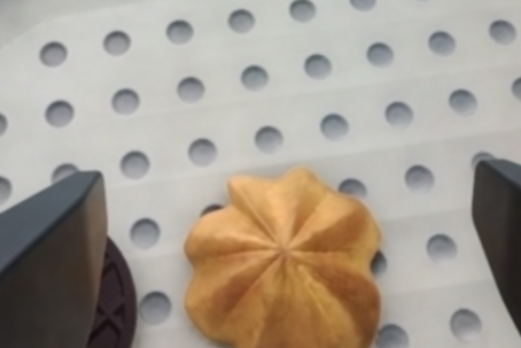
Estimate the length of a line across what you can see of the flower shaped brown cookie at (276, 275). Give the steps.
Actual size ~ 3.7 cm
Opposite edges: (192, 275), (371, 275)
Size in the image = 371 - 192 = 179 px
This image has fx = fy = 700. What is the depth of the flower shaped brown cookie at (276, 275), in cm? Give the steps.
Depth = focal length * actual size / size in the image = 700 * 3.7 / 179 = 14.5 cm
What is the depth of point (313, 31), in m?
0.18
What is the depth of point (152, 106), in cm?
16.9
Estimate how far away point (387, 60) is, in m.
0.17
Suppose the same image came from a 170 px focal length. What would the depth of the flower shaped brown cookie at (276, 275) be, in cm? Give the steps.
Depth = focal length * actual size / size in the image = 170 * 3.7 / 179 = 3.5 cm
